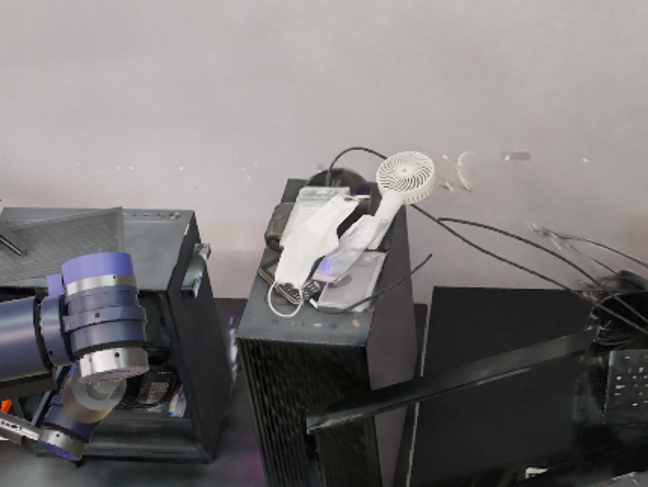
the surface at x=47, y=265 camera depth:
2.24 metres
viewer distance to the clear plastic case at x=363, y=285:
2.13 metres
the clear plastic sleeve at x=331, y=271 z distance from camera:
2.16 metres
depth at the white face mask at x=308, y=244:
2.18 metres
